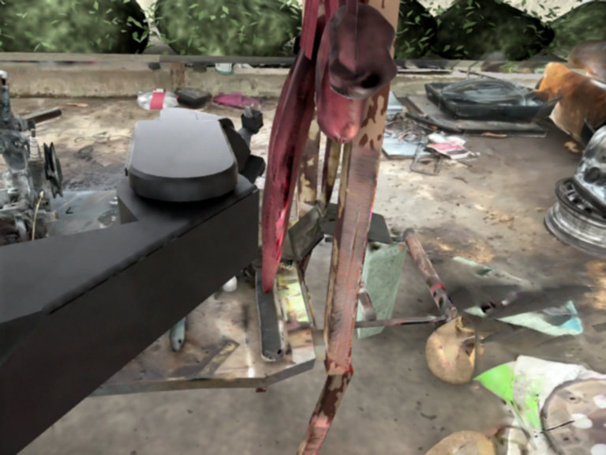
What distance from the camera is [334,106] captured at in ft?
1.604

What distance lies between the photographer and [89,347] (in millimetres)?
262

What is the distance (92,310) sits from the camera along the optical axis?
0.845 ft

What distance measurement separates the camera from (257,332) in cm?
70.4

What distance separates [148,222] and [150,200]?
0.036m

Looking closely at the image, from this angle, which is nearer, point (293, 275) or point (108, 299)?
point (108, 299)

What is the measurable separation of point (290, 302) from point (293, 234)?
0.651ft

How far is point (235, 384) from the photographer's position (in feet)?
2.101

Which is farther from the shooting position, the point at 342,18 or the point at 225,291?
the point at 225,291

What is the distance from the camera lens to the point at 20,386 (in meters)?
0.227

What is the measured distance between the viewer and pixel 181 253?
0.317 meters

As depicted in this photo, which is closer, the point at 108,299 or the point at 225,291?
the point at 108,299

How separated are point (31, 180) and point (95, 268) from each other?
64.9 cm

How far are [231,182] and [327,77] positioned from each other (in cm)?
18.0

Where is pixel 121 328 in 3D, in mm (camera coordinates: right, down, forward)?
(-102, 57, 282)

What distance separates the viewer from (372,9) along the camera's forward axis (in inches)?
15.82

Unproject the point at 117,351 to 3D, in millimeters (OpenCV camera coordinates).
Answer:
(-105, 70, 283)
